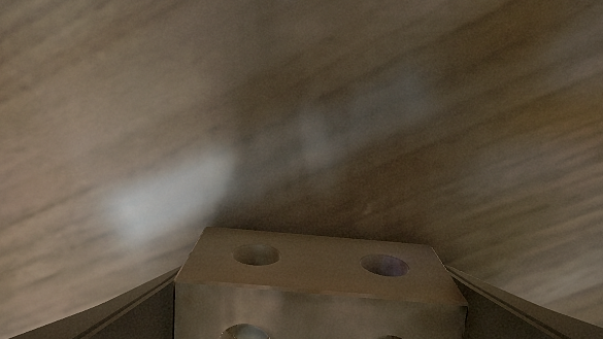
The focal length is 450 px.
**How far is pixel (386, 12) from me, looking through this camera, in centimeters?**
10.6cm.

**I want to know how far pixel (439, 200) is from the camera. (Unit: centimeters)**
11.7cm.

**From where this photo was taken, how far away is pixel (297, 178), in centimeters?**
11.7cm.

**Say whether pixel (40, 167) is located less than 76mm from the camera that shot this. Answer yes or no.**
No.

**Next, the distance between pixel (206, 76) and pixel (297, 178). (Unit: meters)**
0.034m.

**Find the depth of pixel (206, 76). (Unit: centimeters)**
11.1cm.

